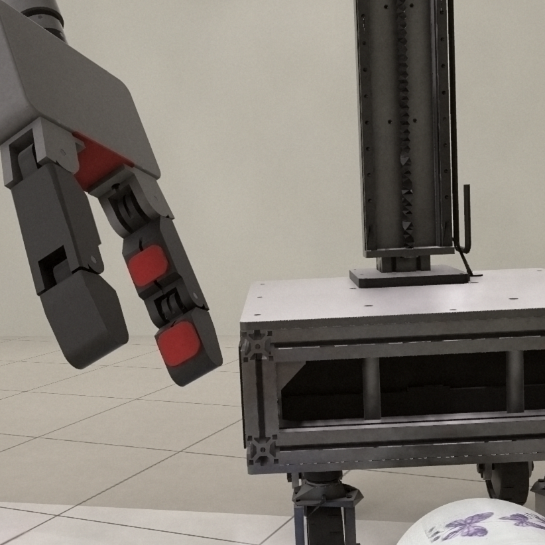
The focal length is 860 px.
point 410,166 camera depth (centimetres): 135
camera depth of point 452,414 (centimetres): 122
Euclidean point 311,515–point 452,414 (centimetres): 26
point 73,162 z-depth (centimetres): 64
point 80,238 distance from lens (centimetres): 59
